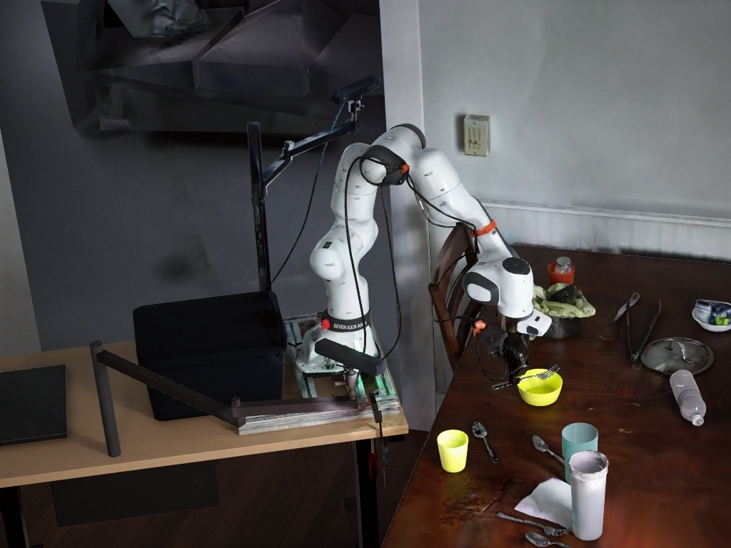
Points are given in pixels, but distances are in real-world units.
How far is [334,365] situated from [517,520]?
0.73 meters

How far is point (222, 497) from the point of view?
17.462 ft

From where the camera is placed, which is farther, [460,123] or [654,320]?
[460,123]

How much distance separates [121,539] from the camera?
16.951 feet

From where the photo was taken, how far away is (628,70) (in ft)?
15.46

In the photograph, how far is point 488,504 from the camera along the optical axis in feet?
13.07

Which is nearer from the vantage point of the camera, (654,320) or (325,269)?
(325,269)

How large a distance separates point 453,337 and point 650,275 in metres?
0.67

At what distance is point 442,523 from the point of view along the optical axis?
3.93 metres

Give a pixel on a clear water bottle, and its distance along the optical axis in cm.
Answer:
(682, 394), 423.4 cm

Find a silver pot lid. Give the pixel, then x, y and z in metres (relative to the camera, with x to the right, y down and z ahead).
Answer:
(668, 359), at (0.815, 0.229, 4.457)

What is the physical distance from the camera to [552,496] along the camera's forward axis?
3993mm

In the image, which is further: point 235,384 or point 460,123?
point 460,123

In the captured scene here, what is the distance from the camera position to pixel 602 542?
12.589ft

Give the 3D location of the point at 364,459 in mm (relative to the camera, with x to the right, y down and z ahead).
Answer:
(-3, 514, 4602)

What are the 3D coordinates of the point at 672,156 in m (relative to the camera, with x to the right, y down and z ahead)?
(0.890, -0.340, 4.802)

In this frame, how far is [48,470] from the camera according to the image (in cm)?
415.4

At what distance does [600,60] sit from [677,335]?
81.3 cm

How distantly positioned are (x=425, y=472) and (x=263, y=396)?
0.50 m

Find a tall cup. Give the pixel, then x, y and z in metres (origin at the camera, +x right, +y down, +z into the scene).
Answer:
(588, 479), at (0.503, 0.465, 3.743)
